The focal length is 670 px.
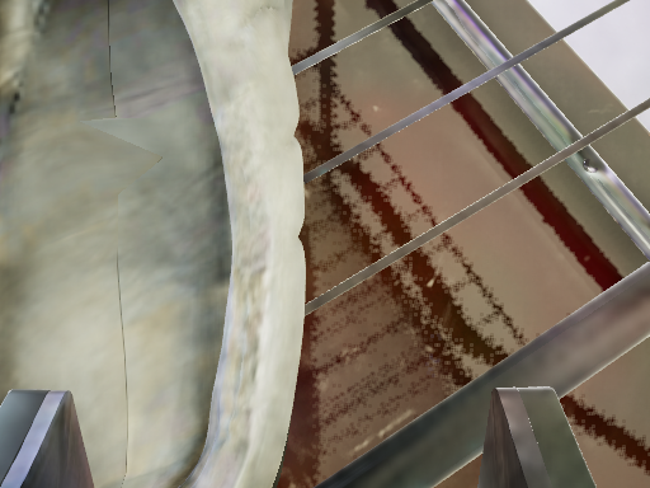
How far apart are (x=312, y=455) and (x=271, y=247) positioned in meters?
0.191

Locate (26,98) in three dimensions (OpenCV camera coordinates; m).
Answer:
(-0.066, -0.032, 0.149)

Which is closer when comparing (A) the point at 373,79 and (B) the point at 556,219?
(B) the point at 556,219

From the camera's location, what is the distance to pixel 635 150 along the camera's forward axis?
0.339 meters

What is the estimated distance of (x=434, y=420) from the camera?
147 millimetres

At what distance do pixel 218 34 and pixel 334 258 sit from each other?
203mm

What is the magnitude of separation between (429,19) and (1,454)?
0.342 meters

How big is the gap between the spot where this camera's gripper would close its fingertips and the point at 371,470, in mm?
59

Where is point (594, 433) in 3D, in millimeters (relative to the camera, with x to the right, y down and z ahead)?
(116, 82, 290)

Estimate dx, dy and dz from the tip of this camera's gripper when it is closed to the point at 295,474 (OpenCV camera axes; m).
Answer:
(-0.008, 0.073, 0.193)

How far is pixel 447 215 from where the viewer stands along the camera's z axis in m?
0.327

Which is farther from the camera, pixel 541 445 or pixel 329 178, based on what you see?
pixel 329 178

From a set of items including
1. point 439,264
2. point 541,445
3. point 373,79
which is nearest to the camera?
point 541,445

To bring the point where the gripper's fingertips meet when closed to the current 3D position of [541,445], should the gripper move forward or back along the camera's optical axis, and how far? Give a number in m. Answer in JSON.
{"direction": "back", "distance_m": 0.017}

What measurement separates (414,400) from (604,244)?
12.0 centimetres

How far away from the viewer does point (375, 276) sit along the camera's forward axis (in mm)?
316

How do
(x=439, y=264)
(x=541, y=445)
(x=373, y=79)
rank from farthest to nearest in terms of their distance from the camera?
(x=373, y=79) > (x=439, y=264) > (x=541, y=445)

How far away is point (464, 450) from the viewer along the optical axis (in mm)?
144

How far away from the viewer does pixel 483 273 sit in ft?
1.037

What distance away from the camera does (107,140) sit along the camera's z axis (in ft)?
0.475

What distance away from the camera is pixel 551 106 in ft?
1.021

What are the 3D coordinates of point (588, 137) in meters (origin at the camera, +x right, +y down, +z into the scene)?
(0.069, -0.028, 0.176)

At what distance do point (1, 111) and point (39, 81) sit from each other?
0.034 feet

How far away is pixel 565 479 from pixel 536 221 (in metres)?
0.270

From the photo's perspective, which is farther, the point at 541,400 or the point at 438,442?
the point at 438,442

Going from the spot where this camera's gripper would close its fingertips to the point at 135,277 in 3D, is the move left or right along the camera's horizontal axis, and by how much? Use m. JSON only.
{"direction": "left", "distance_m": 0.033}

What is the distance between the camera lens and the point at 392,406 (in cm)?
29.4
